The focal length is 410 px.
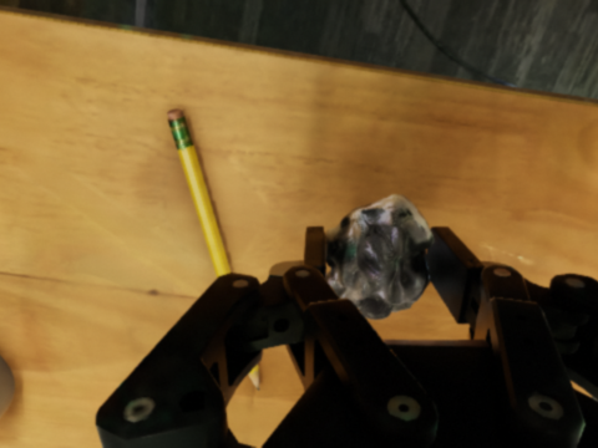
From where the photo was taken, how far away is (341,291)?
0.549ft

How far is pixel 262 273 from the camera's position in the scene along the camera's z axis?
24.1 centimetres

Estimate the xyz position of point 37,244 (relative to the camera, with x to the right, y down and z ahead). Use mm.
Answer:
(-149, 12, 234)

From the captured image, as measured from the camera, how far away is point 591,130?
0.677 feet

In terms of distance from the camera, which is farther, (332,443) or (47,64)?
(47,64)

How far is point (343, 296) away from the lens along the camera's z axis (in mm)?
166

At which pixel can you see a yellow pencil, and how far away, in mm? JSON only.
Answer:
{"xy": [194, 167], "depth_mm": 208}

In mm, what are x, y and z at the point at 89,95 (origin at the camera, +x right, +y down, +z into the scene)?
(-103, -63, 201)

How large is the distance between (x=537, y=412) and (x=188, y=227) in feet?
0.63

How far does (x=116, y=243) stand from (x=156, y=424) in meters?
0.18

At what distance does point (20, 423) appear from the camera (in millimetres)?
291

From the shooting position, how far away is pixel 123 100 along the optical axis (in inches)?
7.94

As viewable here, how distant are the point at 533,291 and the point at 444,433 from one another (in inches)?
2.72

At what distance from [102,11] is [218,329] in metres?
1.08

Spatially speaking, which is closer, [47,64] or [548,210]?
[47,64]

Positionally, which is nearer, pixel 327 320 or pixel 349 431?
pixel 349 431

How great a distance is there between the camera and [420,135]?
0.21 m

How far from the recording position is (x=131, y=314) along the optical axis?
0.829 feet
